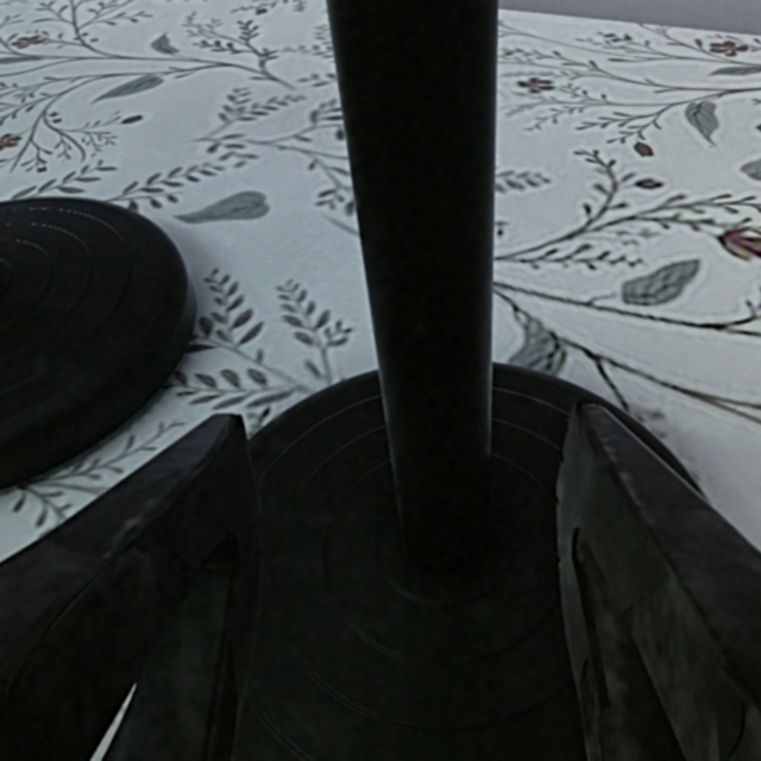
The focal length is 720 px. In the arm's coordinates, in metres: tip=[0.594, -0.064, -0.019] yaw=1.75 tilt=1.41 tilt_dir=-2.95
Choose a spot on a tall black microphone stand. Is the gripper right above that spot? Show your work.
Tall black microphone stand: pixel (71, 295)
Going straight down, the gripper lands at: (433, 631)
Gap right in the image: about -0.098 m
Gap up in the image: about 0.096 m
Image right, in the arm's axes = (cos(yaw), sin(yaw)) = (cos(1.75), sin(1.75)) = (-0.178, 0.984)
Image up, in the arm's axes = (-sin(yaw), cos(yaw)) = (-0.984, -0.178)
Move = gap right * image right + gap up * image up = -0.098 * (-0.178, 0.984) + 0.096 * (-0.984, -0.178) = (-0.077, -0.114) m
New position = tip + move = (0.594, -0.064) + (-0.077, -0.114) = (0.517, -0.178) m
Distance to move = sqrt((-0.077)^2 + (-0.114)^2) = 0.138 m
Lined up (within 0.02 m)? 0.138 >= 0.02, so no
